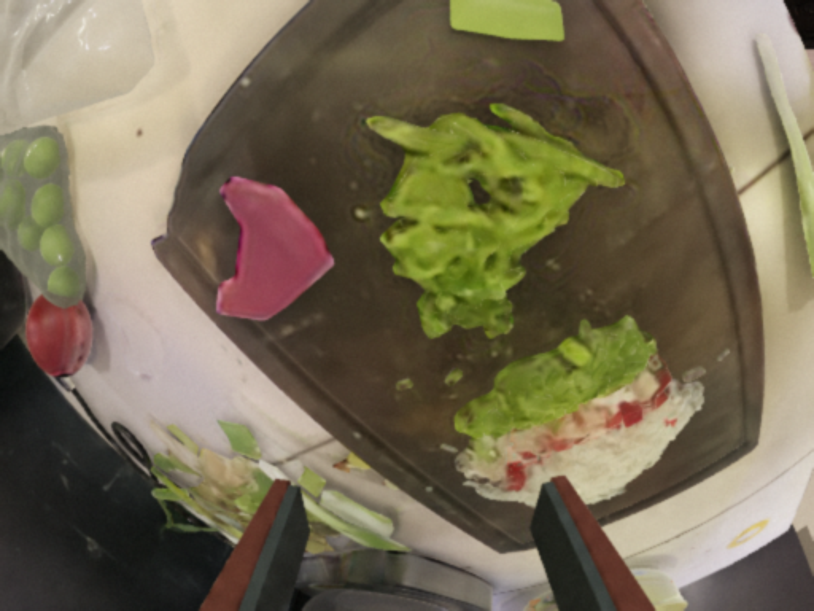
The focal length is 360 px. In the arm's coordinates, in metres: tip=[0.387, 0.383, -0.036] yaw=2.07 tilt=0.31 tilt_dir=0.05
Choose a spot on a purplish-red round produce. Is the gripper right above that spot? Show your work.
Purplish-red round produce: at (62, 341)
Spot straight below the gripper: (436, 375)
Offset right in the picture ≈ -0.222 m
Offset up in the picture ≈ 0.004 m
Picture right, in the arm's axes = (cos(yaw), sin(yaw)) = (cos(2.07), sin(2.07)) = (-0.479, 0.878)
Picture up, in the arm's axes = (-sin(yaw), cos(yaw)) = (-0.878, -0.479)
Move = offset right × picture right + offset up × picture up = -0.222 × (-0.479, 0.878) + 0.004 × (-0.878, -0.479) = (0.103, -0.197) m
New position = tip + move = (0.387, 0.383) + (0.103, -0.197) = (0.490, 0.186) m
Length of the move = √(0.103² + (-0.197)²) = 0.222 m
Lined up (within 0.02 m)? 0.222 ≥ 0.02, so no
